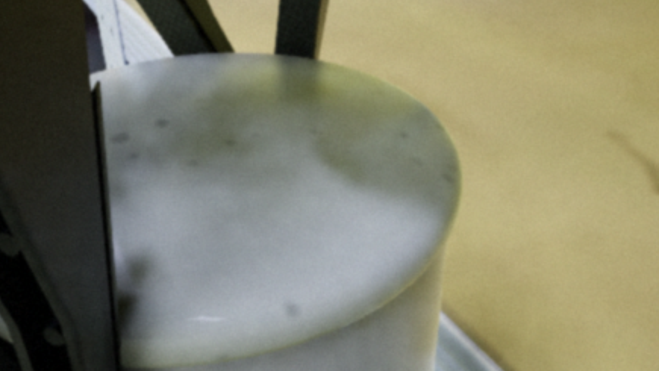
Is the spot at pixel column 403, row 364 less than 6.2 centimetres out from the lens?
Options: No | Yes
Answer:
No
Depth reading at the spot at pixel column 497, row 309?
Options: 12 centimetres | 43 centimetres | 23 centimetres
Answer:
23 centimetres
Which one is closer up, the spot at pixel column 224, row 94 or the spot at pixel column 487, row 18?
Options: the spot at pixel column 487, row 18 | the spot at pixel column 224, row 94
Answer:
the spot at pixel column 224, row 94
